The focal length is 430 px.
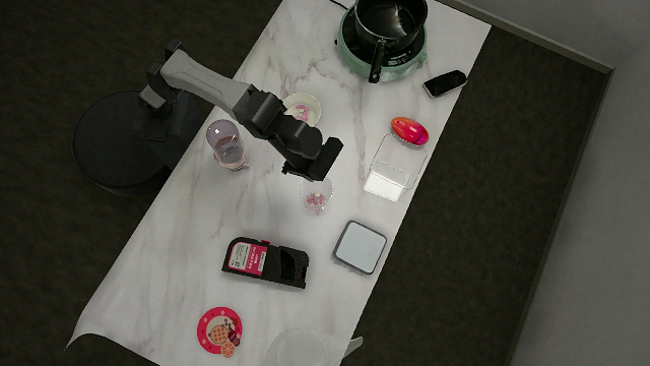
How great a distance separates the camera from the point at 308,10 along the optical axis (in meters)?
1.40

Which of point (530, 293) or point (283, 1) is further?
point (530, 293)

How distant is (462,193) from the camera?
1972mm

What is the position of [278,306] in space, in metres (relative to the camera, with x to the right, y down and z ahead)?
(-0.122, 0.325, 1.119)

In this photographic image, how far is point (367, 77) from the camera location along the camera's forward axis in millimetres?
1314

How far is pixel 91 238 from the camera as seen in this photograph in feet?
6.08

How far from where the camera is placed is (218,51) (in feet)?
7.06

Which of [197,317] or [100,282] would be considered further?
[100,282]

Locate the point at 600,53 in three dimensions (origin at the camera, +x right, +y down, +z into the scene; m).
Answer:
(1.366, -0.642, 2.108)

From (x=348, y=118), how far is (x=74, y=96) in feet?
4.94

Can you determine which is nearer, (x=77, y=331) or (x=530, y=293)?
(x=77, y=331)

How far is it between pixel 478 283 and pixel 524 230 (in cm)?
33.2

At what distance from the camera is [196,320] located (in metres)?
1.10

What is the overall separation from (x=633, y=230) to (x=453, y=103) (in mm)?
730

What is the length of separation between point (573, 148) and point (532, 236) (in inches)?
19.76

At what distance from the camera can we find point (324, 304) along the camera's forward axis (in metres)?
1.12

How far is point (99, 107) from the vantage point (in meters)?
1.80
